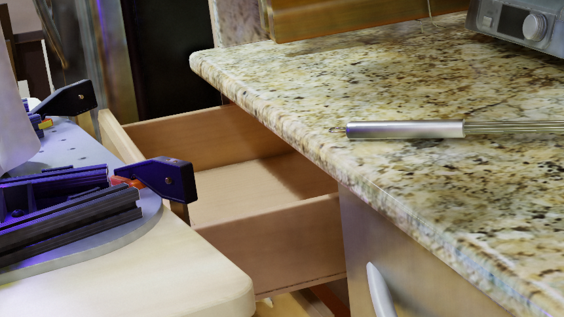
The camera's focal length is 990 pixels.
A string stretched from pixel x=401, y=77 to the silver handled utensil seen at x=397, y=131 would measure twenty-five centimetres.
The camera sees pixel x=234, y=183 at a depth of one hundred forty centimetres.
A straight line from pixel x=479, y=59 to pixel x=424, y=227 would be fifty-one centimetres long.
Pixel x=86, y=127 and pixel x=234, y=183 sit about thirty-four centimetres from each other.
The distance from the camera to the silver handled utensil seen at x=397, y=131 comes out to ninety-six centimetres.
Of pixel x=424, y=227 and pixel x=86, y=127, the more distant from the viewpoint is pixel x=86, y=127.
